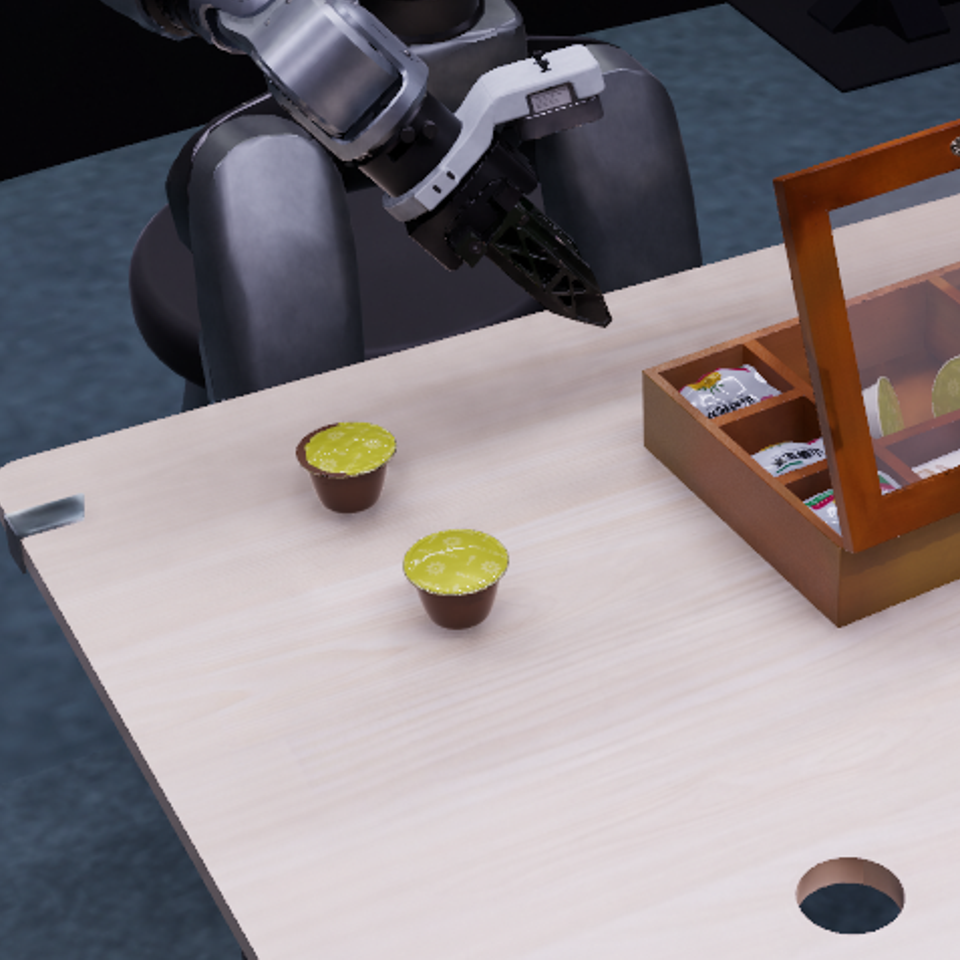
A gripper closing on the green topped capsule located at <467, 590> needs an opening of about 0.05 m.
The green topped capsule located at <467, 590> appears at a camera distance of 1.38 m.
